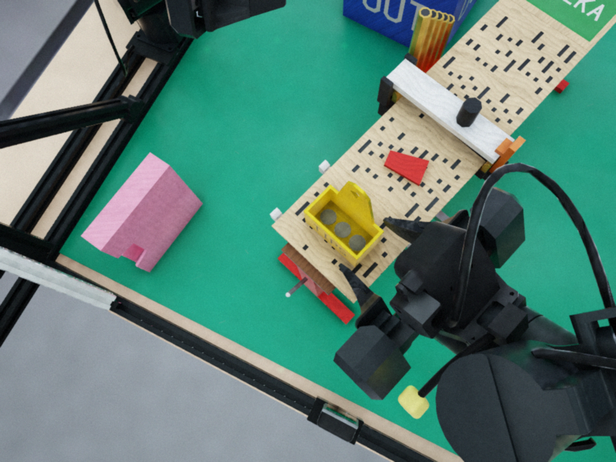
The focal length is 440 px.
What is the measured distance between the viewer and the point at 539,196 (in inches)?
22.69

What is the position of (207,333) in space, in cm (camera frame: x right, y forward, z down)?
(-12.8, 55.8, 13.0)

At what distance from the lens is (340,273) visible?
0.42 m

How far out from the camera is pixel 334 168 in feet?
1.47

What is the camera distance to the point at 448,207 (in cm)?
57.9

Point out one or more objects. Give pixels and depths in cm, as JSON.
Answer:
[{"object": "pink notched block", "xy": [147, 202], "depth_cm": 48.1}, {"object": "yellow tip box", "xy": [347, 201], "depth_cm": 39.7}, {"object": "red trapezoidal block", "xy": [418, 168], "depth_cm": 43.8}, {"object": "organ", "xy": [443, 105], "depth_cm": 43.2}]

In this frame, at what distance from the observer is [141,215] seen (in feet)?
1.59

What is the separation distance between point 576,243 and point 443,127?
257 mm

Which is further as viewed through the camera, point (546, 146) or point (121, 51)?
point (121, 51)

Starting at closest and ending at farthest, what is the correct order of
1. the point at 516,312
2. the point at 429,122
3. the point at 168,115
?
the point at 516,312 < the point at 429,122 < the point at 168,115

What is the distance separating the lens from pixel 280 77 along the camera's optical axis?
25.45 inches

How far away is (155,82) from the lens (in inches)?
25.11

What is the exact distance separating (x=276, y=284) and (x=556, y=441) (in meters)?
0.40

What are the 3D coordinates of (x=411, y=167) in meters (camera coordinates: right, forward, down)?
(0.103, 0.438, -0.063)

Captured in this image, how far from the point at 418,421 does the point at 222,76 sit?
0.54m

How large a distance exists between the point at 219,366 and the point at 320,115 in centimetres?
36.2

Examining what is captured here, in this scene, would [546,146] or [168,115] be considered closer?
[546,146]

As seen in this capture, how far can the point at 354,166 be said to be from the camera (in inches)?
17.57
